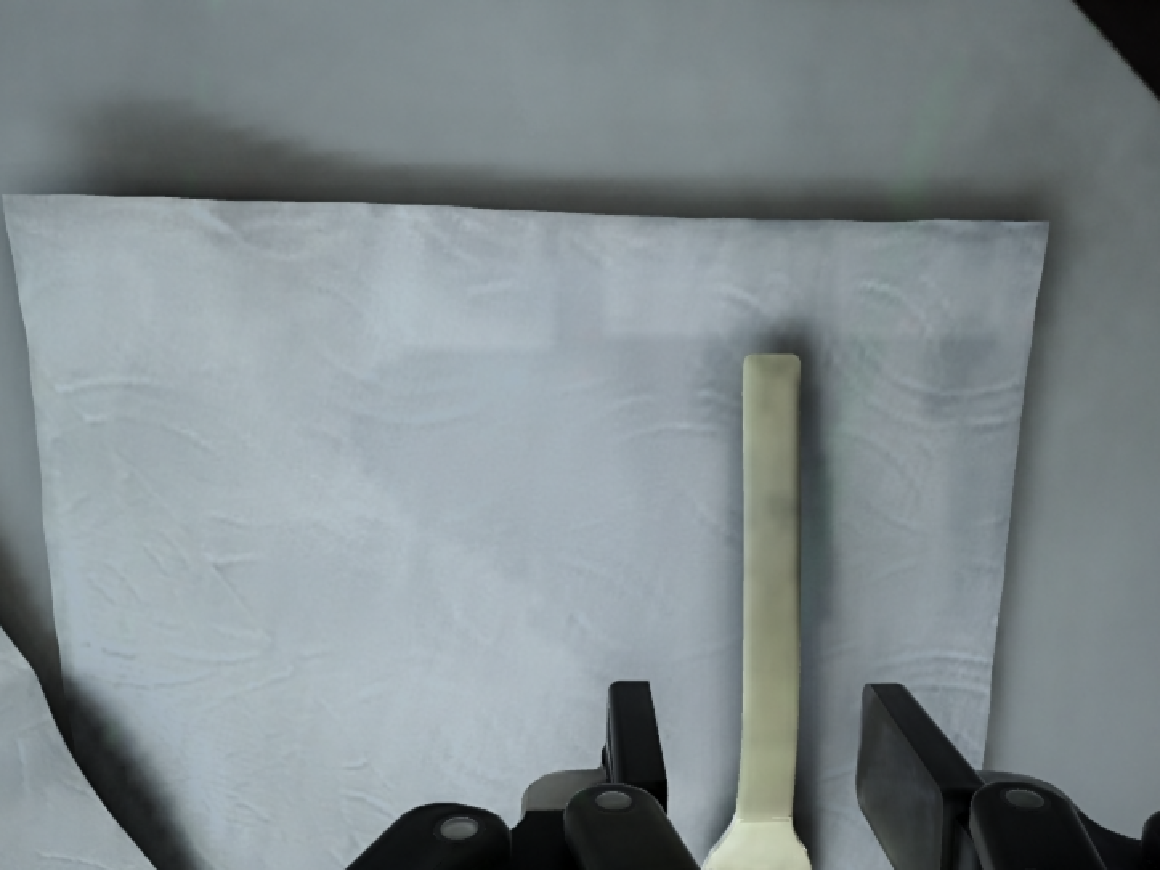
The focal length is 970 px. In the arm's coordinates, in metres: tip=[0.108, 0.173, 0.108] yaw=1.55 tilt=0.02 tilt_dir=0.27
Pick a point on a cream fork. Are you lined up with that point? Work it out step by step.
Cream fork: at (748, 859)
Spot straight below the gripper: (724, 660)
Offset right in the picture ≈ 0.006 m
Offset up in the picture ≈ -0.041 m
Picture right, in the arm's axes = (cos(yaw), sin(yaw)) = (cos(1.55), sin(1.55)) = (0.021, 1.000)
Picture up, in the arm's axes = (-sin(yaw), cos(yaw)) = (-1.000, 0.021)
Move = offset right × picture right + offset up × picture up = 0.006 × (0.021, 1.000) + (-0.041) × (-1.000, 0.021) = (0.041, 0.005) m
New position = tip + move = (0.108, 0.173) + (0.041, 0.005) = (0.149, 0.178) m
Length of the move = √(0.041² + 0.005²) = 0.041 m
Lined up (within 0.02 m)? 0.041 ≥ 0.02, so no
